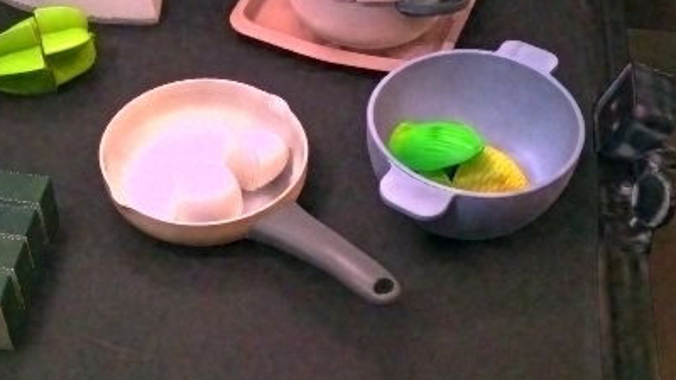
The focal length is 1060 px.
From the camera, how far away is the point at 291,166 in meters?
0.621

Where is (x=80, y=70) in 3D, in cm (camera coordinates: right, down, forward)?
(-16.4, -7.6, 66.5)

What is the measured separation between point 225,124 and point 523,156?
17.9 centimetres

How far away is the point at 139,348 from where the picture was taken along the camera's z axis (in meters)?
0.539

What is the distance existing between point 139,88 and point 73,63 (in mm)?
45

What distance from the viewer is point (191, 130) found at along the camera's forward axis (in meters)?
0.644

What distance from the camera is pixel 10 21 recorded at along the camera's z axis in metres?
0.720

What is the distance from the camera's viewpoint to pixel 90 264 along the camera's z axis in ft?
1.888

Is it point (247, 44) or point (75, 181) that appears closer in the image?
point (75, 181)

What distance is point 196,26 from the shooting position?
2.376 ft

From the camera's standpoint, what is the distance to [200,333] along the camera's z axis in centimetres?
54.8

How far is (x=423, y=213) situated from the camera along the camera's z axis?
54.3 centimetres

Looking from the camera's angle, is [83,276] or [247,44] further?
[247,44]

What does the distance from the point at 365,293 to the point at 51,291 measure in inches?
6.76

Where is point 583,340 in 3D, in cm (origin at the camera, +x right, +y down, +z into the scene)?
(12.6, 7.8, 55.8)

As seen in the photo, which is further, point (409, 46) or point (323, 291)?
point (409, 46)

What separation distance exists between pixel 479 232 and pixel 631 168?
116 millimetres
